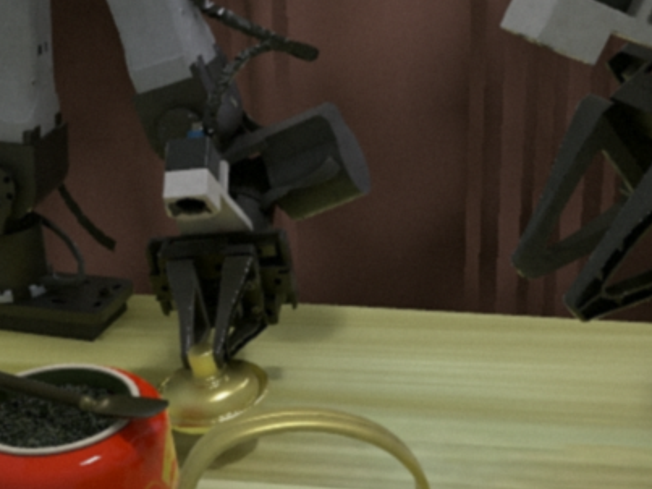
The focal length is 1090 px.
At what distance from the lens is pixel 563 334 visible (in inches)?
33.75

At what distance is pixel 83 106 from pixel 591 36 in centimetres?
177.6

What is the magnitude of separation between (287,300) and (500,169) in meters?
1.137

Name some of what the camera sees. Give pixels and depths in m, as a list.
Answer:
- black tea scoop (71, 399): 0.573 m

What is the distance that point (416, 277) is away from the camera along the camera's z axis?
198.8 centimetres

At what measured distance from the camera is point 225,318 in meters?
0.704

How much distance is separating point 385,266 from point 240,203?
1202 mm

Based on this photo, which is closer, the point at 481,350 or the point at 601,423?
the point at 601,423

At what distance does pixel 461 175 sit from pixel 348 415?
4.962 feet

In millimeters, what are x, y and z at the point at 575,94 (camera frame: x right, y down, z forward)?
(394, -237, 1789)

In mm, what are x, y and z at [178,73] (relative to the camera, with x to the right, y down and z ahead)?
(-105, -122, 773)

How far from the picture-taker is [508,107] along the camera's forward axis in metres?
1.828

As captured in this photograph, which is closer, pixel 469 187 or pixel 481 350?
pixel 481 350

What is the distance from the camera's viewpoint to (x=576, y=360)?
818 millimetres

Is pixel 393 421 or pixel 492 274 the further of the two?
pixel 492 274

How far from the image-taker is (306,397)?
2.548 feet

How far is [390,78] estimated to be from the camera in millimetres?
1847

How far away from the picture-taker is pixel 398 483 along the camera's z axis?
2.220 ft
